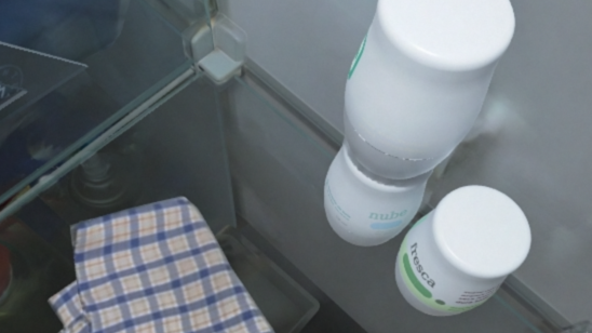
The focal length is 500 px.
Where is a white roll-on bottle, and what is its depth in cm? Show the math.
Pixel: (447, 262)
Edge pixels: (415, 297), (513, 200)
Size in pixels = √((513 − 415)² + (297 − 200)²) = 138 px
Real size ≈ 6.8 cm
Distance from the camera = focal length × real size ÷ size in pixels = 500 × 6.8 ÷ 138 = 24.6 cm
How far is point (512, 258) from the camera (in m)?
0.225
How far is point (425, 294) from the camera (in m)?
0.258
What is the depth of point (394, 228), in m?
0.272
